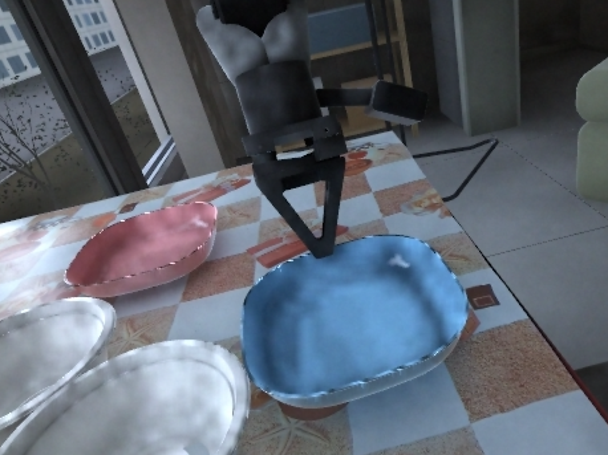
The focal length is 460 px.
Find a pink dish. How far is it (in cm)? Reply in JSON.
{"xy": [154, 251], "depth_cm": 50.6}
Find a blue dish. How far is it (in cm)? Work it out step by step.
Position in the image: (344, 323)
Endpoints: (241, 356), (460, 283)
Span in pixels = √((460 - 241)² + (356 - 283)²) = 231 px
Real span ≈ 14.7 cm
Distance from the camera = focal length × real span / span in pixels = 460 × 14.7 / 231 = 29.3 cm
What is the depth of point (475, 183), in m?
1.734
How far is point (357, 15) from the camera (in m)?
2.025
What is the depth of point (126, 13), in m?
1.764
